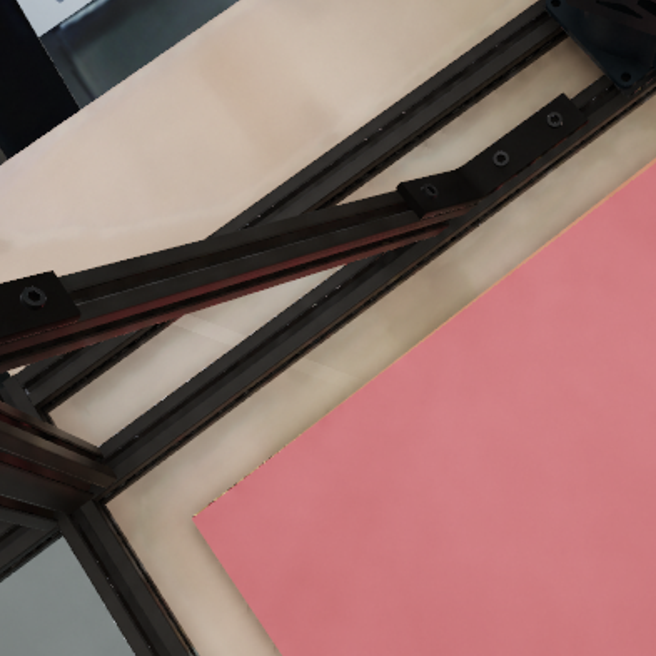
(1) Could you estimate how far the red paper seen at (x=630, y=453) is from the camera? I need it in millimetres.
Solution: 541 mm
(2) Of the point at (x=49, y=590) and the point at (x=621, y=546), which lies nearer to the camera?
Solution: The point at (x=621, y=546)
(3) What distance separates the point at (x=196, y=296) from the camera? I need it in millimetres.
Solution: 453 mm
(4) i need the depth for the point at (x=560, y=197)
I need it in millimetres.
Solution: 582 mm
